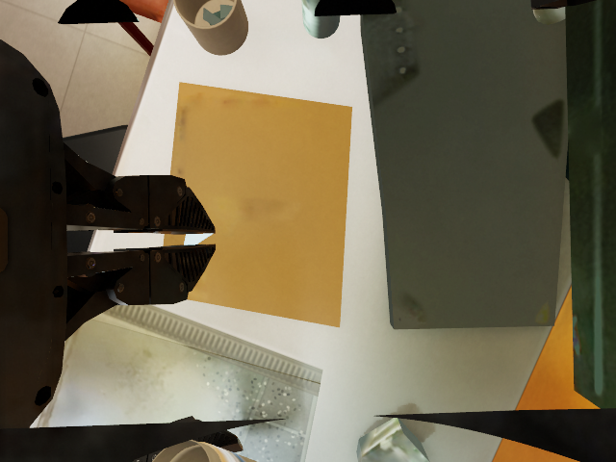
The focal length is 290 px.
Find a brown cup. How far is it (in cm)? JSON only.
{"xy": [216, 43], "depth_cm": 28.7}
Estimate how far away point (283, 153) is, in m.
0.311
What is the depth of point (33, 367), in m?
0.062
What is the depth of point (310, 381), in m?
0.326
